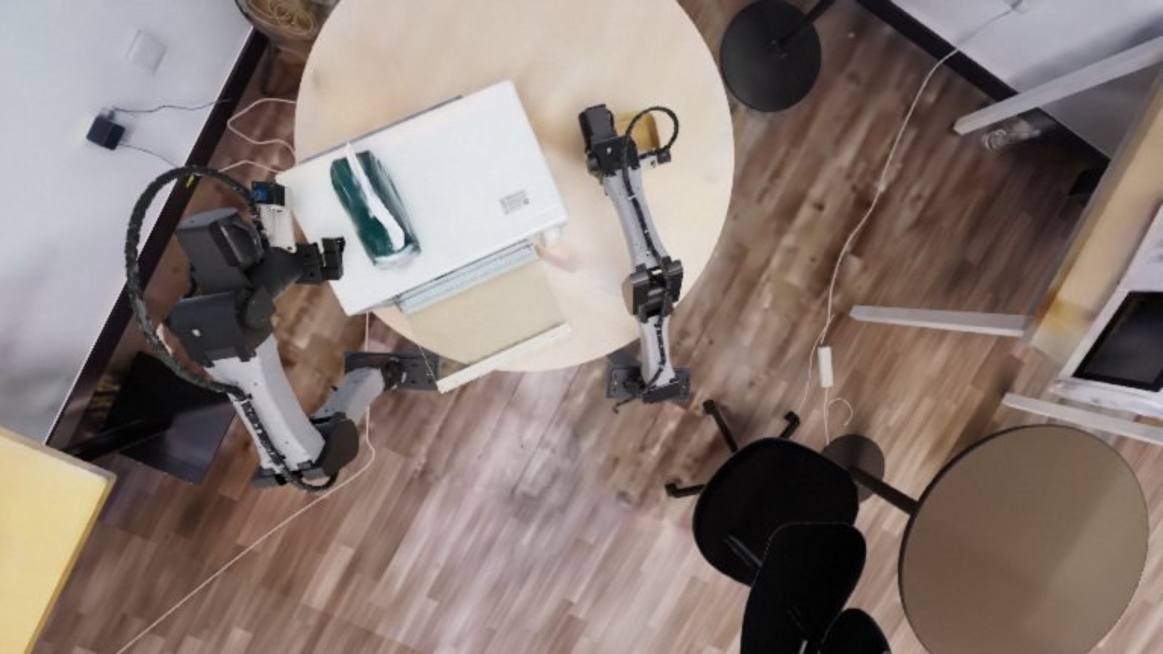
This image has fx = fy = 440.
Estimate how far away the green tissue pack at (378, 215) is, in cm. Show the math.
Real size ≈ 18.6 cm
Endpoints: (345, 151), (403, 264)
Size in the image = √((403 - 345)² + (264 - 151)²) = 127 px
Distance = focal length × real size / size in the image = 440 × 18.6 / 127 = 64.4 cm
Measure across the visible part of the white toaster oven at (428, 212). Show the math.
Real size ≈ 52.9 cm
Endpoints: (390, 123), (496, 367)
Size in the image = √((496 - 390)² + (367 - 123)²) = 266 px
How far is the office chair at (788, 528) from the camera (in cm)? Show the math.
Real size ≈ 57.4 cm
Endpoints: (698, 547), (856, 515)
Size in the image = √((856 - 698)² + (547 - 515)²) = 161 px
Distance = focal length × real size / size in the image = 440 × 57.4 / 161 = 156.9 cm
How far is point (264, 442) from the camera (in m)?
0.548
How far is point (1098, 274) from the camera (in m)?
1.212
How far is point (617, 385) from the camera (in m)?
1.089
